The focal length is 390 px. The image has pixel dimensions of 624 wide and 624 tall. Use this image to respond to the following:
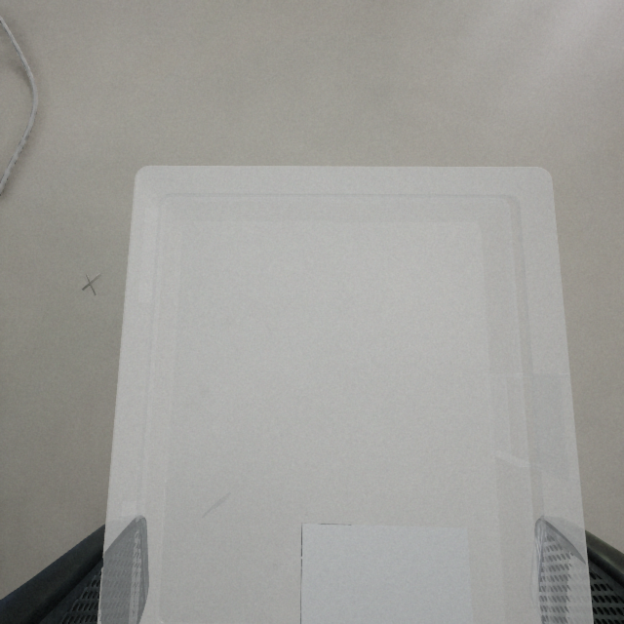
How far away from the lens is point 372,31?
0.187 m

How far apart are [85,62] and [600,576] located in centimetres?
25.4

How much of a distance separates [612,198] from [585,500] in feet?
0.427

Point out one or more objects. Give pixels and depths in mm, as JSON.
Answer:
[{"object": "earphone cable", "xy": [19, 147], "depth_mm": 172}]

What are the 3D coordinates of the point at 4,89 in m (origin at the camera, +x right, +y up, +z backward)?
(-0.142, 0.103, -0.180)

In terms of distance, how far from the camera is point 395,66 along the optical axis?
0.604 ft

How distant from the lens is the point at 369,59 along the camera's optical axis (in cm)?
18.5

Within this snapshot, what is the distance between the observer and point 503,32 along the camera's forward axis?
188mm

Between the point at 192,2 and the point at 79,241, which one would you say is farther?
the point at 192,2

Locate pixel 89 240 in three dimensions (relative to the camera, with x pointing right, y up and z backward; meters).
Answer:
(-0.096, 0.031, -0.168)

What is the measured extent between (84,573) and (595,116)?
0.810 feet

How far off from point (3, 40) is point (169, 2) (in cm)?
8.0

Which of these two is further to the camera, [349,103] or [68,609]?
[349,103]

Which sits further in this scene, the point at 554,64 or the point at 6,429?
the point at 554,64

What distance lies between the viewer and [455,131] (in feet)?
0.587

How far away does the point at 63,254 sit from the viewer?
16.7cm

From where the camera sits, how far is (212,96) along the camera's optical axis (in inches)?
7.10

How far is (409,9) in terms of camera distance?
0.622 feet
